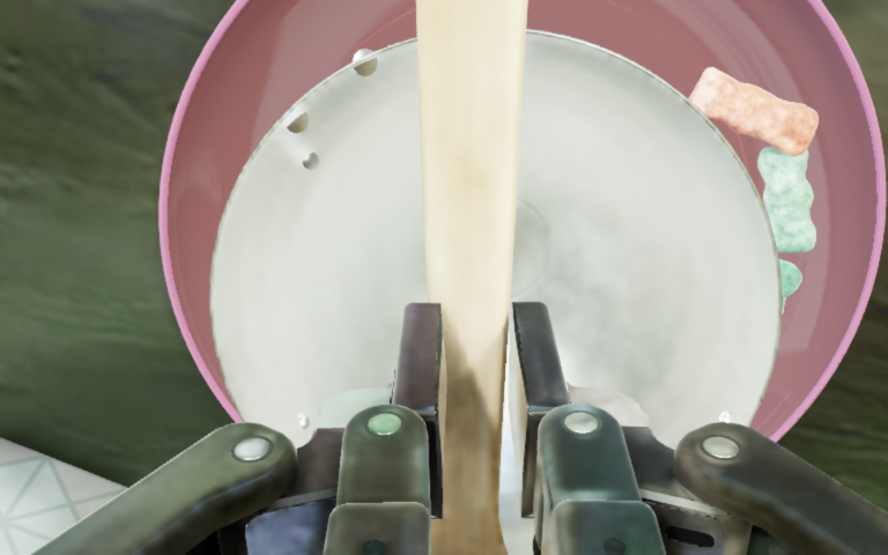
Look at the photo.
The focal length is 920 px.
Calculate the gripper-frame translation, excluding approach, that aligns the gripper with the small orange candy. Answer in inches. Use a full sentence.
To center the small orange candy on the tool axis, the gripper moves 3.1 inches to the right and 1.0 inches up.
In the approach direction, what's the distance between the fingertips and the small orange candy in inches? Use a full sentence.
To be level with the small orange candy, the gripper must still advance 2.8 inches.
